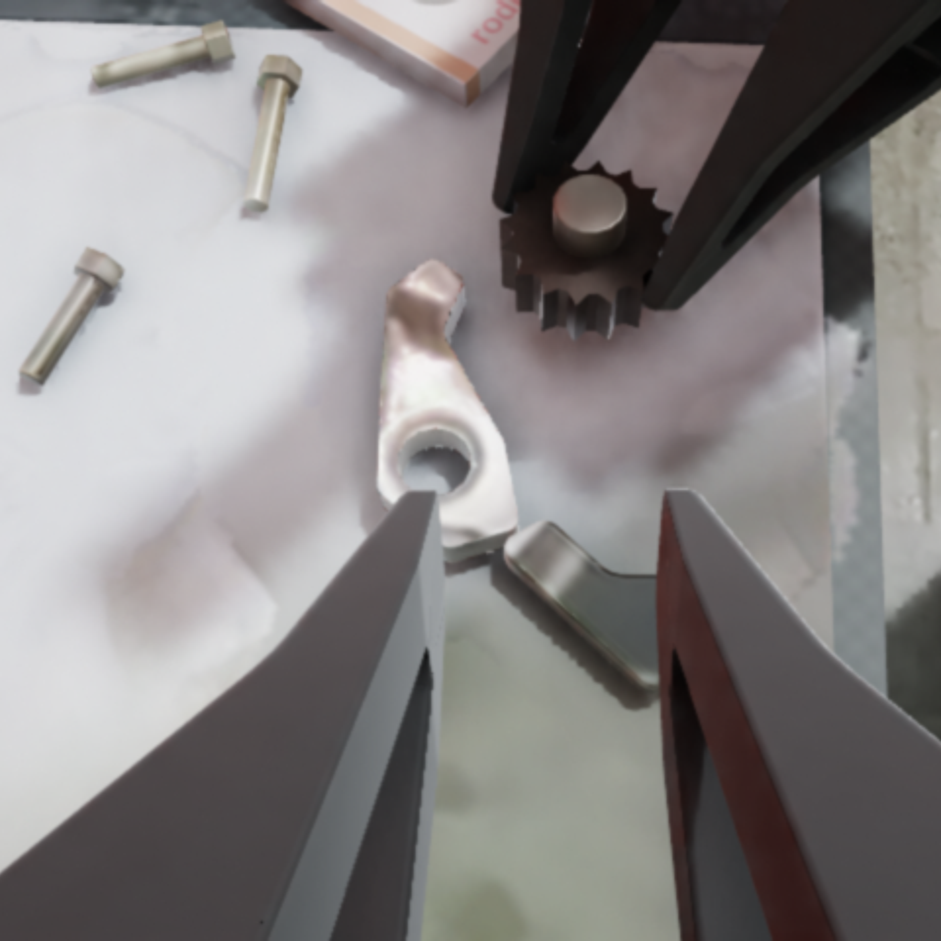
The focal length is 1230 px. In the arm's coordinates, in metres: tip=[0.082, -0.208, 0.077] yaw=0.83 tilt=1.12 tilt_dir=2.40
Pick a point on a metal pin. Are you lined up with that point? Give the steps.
Metal pin: at (602, 218)
Where the gripper would land if it went straight down: (555, 760)
Gap right in the image ≈ 0.009 m
Gap up in the image ≈ 0.084 m
Image right, in the arm's axes = (cos(yaw), sin(yaw)) = (cos(0.83), sin(0.83)) = (0.675, 0.738)
Image up, in the arm's axes = (-sin(yaw), cos(yaw)) = (-0.738, 0.675)
Move = gap right × image right + gap up × image up = 0.009 × (0.675, 0.738) + 0.084 × (-0.738, 0.675) = (-0.056, 0.063) m
Goal = tip + move = (0.082, -0.208) + (-0.056, 0.063) = (0.026, -0.145) m
Length of the move = √((-0.056)² + 0.063²) = 0.084 m
Lined up (within 0.02 m)? 0.084 ≥ 0.02, so no
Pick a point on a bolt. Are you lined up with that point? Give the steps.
Bolt: at (279, 67)
Where the gripper would land if it went straight down: (555, 760)
Gap right in the image ≈ -0.060 m
Gap up in the image ≈ 0.150 m
Image right, in the arm's axes = (cos(yaw), sin(yaw)) = (cos(0.83), sin(0.83)) = (0.675, 0.738)
Image up, in the arm's axes = (-sin(yaw), cos(yaw)) = (-0.738, 0.675)
Move = gap right × image right + gap up × image up = -0.060 × (0.675, 0.738) + 0.150 × (-0.738, 0.675) = (-0.151, 0.057) m
Goal = tip + move = (0.082, -0.208) + (-0.151, 0.057) = (-0.069, -0.151) m
Length of the move = √((-0.151)² + 0.057²) = 0.161 m
Lined up (within 0.02 m)? 0.161 ≥ 0.02, so no
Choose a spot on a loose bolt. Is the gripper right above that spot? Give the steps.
Loose bolt: at (130, 69)
Where the gripper would land if it went straight down: (555, 760)
Gap right in the image ≈ -0.094 m
Gap up in the image ≈ 0.154 m
Image right, in the arm's axes = (cos(yaw), sin(yaw)) = (cos(0.83), sin(0.83)) = (0.675, 0.738)
Image up, in the arm's axes = (-sin(yaw), cos(yaw)) = (-0.738, 0.675)
Move = gap right × image right + gap up × image up = -0.094 × (0.675, 0.738) + 0.154 × (-0.738, 0.675) = (-0.177, 0.035) m
Goal = tip + move = (0.082, -0.208) + (-0.177, 0.035) = (-0.095, -0.173) m
Length of the move = √((-0.177)² + 0.035²) = 0.180 m
Lined up (within 0.02 m)? 0.180 ≥ 0.02, so no
